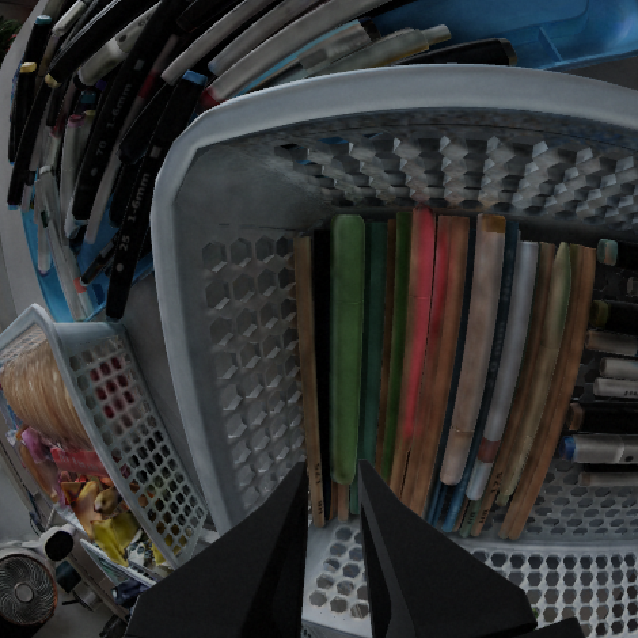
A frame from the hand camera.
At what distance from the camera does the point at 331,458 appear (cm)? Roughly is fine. 17 centimetres
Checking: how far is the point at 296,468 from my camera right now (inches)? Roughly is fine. 4 inches
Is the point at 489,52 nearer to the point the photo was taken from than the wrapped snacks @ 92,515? yes
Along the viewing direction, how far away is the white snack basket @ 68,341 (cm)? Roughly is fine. 18 centimetres
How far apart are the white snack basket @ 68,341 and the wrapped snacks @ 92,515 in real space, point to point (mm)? 130 millimetres
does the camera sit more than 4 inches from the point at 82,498 yes
